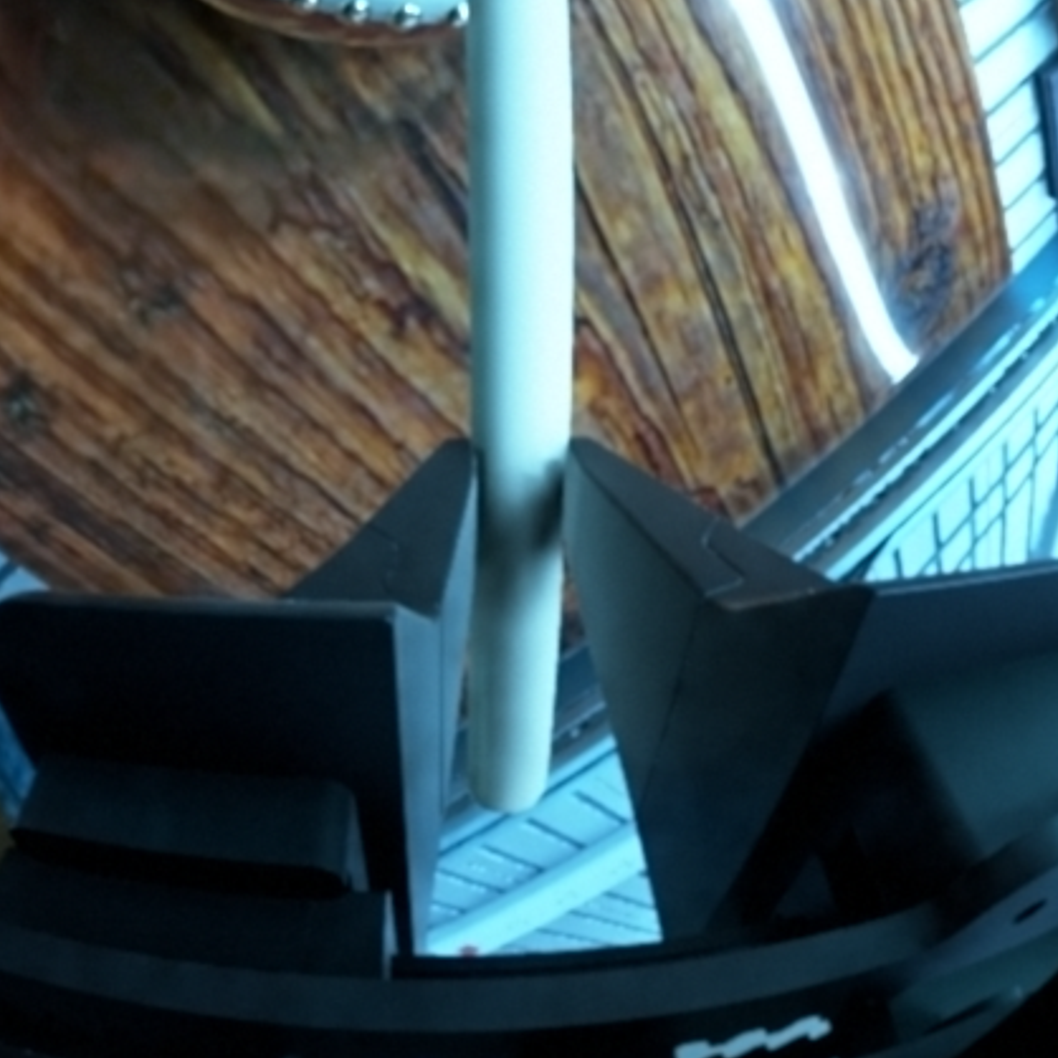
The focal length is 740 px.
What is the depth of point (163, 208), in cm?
27.1
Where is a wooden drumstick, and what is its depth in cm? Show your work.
Position in the image: (530, 110)
Endpoints: (468, 215), (569, 214)
Size in the image = √((569 − 468)² + (215 − 214)²) = 101 px
Real size ≈ 1.4 cm
Distance from the camera = focal length × real size / size in the image = 740 × 1.4 / 101 = 10.3 cm
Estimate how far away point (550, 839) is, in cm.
50.2
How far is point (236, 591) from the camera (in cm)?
37.5
